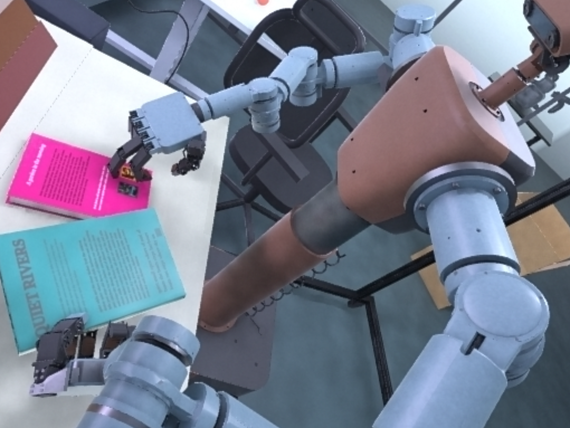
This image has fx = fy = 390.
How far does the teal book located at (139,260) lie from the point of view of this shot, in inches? 25.1 inches.
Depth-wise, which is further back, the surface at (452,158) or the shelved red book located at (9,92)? The surface at (452,158).
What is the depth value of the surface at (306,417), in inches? 67.8 inches.
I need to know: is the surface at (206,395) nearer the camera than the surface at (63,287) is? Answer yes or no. Yes.
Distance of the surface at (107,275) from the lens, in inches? 23.6 inches.
